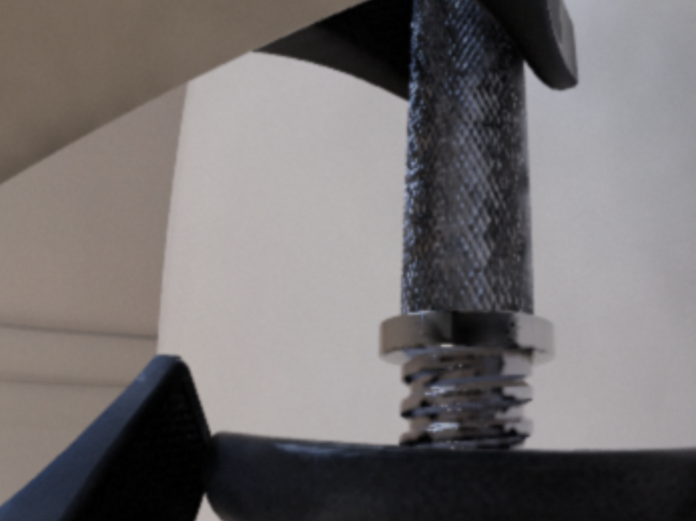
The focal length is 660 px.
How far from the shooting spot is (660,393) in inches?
7.18

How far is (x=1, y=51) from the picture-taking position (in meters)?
0.034

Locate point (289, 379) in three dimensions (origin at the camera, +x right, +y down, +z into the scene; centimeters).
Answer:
(-2.9, 5.9, 32.3)

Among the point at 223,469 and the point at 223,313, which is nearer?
the point at 223,469

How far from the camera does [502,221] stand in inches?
4.54

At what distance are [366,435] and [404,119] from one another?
138mm

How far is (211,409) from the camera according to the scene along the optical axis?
380 mm

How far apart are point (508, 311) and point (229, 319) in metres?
0.283

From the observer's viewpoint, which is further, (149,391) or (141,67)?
(149,391)

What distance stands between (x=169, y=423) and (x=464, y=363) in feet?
0.160

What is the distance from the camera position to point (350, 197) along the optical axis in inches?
11.91

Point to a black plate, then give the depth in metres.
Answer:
[470, 501], 0.070 metres

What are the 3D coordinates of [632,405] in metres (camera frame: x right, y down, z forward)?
(0.087, 0.047, 0.189)

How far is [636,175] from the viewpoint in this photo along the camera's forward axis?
0.641ft

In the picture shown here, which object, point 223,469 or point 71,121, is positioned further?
point 223,469

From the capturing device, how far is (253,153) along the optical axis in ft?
1.222

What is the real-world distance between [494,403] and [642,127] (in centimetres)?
13.2

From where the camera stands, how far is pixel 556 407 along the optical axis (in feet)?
0.689
